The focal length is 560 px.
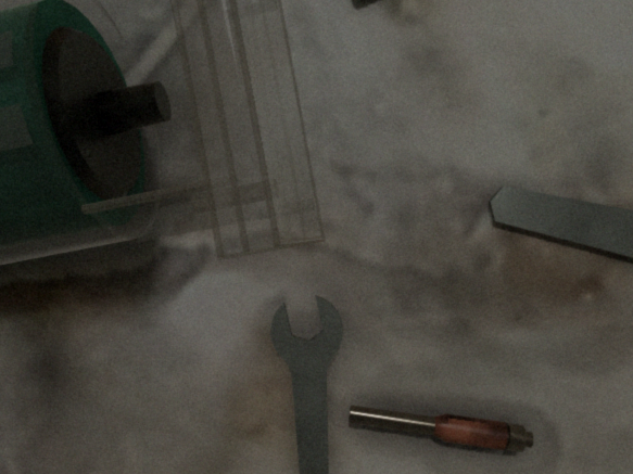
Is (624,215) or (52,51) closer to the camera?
(52,51)

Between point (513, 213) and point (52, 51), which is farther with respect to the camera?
point (513, 213)

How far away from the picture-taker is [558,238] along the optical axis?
189mm

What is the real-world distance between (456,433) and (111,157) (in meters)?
0.14

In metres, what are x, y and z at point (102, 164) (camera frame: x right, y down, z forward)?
(-0.057, -0.019, 0.148)

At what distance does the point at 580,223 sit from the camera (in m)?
0.19

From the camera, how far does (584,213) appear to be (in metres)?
0.19

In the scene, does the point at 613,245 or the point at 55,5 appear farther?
the point at 613,245

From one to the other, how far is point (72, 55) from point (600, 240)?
16.9cm

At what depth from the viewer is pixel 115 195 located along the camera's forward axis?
0.15 m

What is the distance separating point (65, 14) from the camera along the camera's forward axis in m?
0.15

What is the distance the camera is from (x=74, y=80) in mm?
141

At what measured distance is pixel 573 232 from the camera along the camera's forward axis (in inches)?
7.39

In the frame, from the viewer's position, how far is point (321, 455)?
0.629 feet

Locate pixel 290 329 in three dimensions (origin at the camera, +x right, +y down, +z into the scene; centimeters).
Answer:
(-0.9, 3.2, 19.4)

